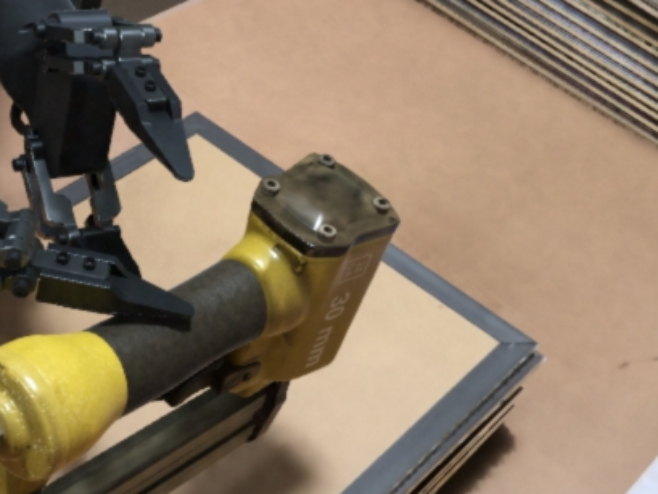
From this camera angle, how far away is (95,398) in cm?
44.5

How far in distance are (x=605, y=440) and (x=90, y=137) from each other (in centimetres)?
45.2

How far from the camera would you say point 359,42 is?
1139 millimetres

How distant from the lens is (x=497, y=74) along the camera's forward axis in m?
1.131

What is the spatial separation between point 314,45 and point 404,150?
15.8 centimetres

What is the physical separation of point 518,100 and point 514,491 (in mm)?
430

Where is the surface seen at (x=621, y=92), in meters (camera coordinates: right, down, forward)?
(0.266, -0.141, 1.082)

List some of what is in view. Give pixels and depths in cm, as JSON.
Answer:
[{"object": "yellow black nail gun", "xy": [250, 298], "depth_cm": 50.9}]

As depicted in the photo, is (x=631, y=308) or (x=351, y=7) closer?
(x=631, y=308)

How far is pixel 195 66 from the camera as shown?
108.3 centimetres

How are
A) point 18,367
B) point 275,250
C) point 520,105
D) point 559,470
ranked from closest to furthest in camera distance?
point 18,367 < point 275,250 < point 559,470 < point 520,105

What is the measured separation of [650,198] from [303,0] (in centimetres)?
38.9

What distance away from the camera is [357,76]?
3.617 ft

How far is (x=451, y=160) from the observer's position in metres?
1.036

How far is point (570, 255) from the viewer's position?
0.970m

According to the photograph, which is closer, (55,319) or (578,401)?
(55,319)

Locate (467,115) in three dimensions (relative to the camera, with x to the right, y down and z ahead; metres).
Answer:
(0.125, -0.119, 1.082)

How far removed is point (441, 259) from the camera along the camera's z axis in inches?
37.37
